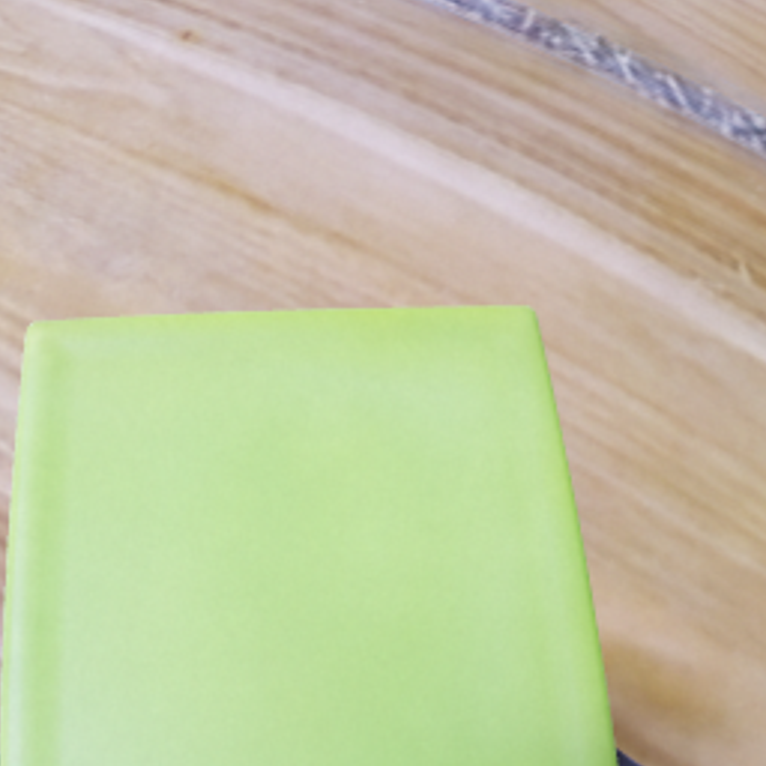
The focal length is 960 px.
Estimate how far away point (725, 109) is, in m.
0.28
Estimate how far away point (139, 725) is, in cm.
7.8
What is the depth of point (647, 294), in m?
0.25
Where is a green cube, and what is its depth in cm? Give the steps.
Location: (198, 677)
Edges: (6, 602), (588, 581)
Size in pixels = sqrt((588 - 6)^2 + (602 - 581)^2) = 582 px
Actual size ≈ 5.3 cm
Depth = focal length * actual size / size in pixels = 960 * 5.3 / 582 = 8.7 cm
